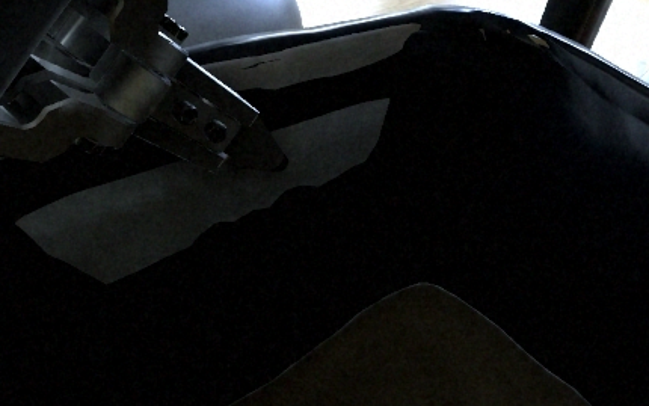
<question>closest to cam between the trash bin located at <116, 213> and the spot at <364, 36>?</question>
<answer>The trash bin located at <116, 213>.</answer>
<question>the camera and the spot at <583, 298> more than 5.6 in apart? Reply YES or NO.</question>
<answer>YES.</answer>
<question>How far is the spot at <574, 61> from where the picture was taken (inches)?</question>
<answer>6.8 in.</answer>
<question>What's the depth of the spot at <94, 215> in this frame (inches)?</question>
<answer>5.0 in.</answer>
